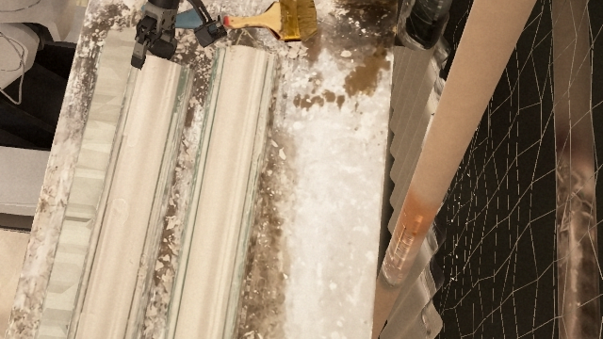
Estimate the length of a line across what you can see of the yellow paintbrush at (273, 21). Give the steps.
Physical size ≈ 18.5 cm
Opposite edges: (223, 21), (316, 21)
Size in the image = 316 − 223 = 93 px
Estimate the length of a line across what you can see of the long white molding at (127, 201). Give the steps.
Physical size ≈ 12.5 cm
Opposite edges: (99, 195), (166, 210)
Size in the image = √((166 − 99)² + (210 − 195)²) = 69 px
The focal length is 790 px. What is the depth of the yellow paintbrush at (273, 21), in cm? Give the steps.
Distance = focal length × physical size / size in the image = 790 × 18.5 / 93 = 157.2 cm
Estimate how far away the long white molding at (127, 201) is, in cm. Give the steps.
Distance = focal length × physical size / size in the image = 790 × 12.5 / 69 = 143.1 cm
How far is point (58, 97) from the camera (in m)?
2.115
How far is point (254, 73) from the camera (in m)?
1.523
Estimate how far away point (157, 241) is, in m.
1.407
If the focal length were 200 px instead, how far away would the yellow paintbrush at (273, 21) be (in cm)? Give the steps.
Distance = focal length × physical size / size in the image = 200 × 18.5 / 93 = 39.8 cm
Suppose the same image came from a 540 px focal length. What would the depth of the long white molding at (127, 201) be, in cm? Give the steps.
Distance = focal length × physical size / size in the image = 540 × 12.5 / 69 = 97.8 cm
